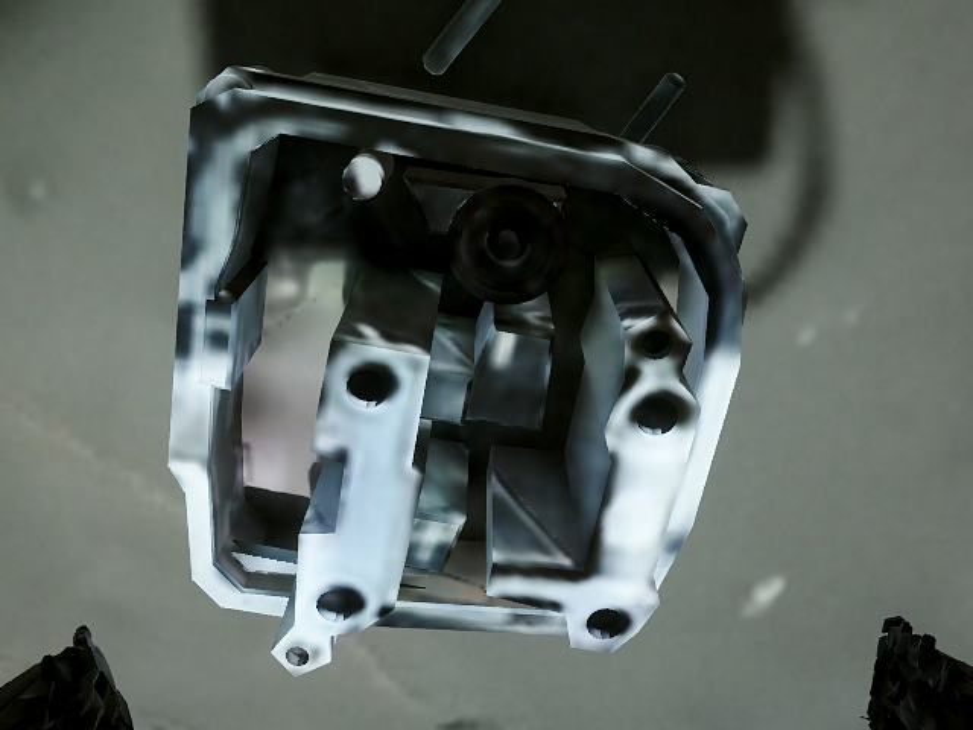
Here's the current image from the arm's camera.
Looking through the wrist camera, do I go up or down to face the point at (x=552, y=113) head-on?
up
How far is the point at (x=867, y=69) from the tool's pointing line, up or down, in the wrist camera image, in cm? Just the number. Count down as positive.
-4.1
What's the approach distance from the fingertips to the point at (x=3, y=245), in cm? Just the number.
17.6
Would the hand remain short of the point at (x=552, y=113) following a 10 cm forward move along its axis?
yes
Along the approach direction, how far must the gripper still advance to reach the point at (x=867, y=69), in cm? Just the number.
18.0
